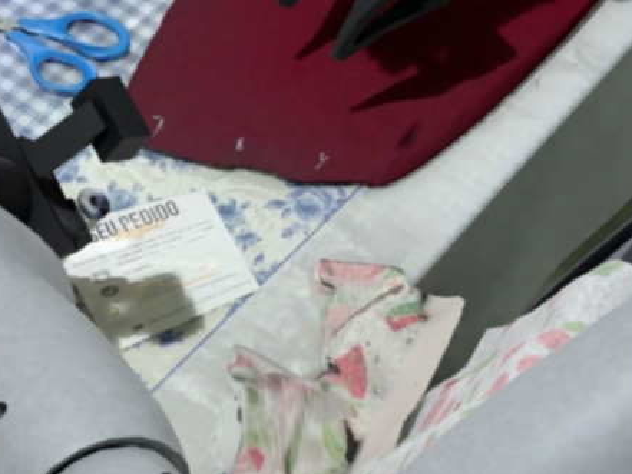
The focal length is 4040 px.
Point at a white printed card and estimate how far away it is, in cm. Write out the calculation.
Position in the image: (168, 259)
Edge pixels: (81, 296), (227, 232)
Size in pixels = sqrt((227 - 81)^2 + (296 - 232)^2) = 159 px
Actual size ≈ 10.2 cm
Distance = focal length * actual size / size in pixels = 4040 * 10.2 / 159 = 259.2 cm
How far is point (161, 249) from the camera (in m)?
2.473
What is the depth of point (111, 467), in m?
1.915
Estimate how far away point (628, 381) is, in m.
1.766
